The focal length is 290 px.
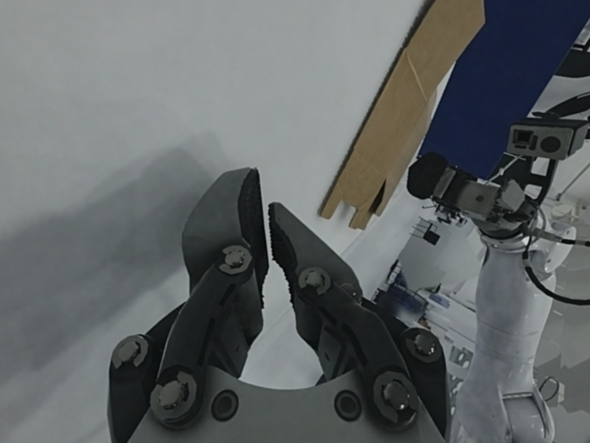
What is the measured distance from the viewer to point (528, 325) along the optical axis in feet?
1.444

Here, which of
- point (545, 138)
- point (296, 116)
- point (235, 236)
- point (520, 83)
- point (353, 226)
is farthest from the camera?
point (520, 83)

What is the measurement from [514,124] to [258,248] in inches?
15.94

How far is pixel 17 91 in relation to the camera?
0.206 feet

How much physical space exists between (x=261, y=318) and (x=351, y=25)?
0.503 feet

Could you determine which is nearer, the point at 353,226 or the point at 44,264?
the point at 44,264

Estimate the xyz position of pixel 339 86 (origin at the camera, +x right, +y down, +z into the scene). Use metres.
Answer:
(0.026, -0.080, 0.173)

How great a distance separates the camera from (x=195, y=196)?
0.120 meters

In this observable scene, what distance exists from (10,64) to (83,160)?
1.00 inches

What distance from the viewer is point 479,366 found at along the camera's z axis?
50.1 cm

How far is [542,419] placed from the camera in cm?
46.6

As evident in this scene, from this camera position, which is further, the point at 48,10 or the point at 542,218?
the point at 542,218

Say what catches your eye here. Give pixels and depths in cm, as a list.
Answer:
- brown flattened carton [390, 127]: 25.2 cm

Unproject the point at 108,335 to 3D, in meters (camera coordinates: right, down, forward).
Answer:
(-0.077, 0.047, 0.116)

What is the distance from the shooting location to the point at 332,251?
0.099 metres

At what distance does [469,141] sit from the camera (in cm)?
81.4

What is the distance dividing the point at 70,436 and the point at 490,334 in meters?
0.555

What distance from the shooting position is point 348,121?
8.07 inches
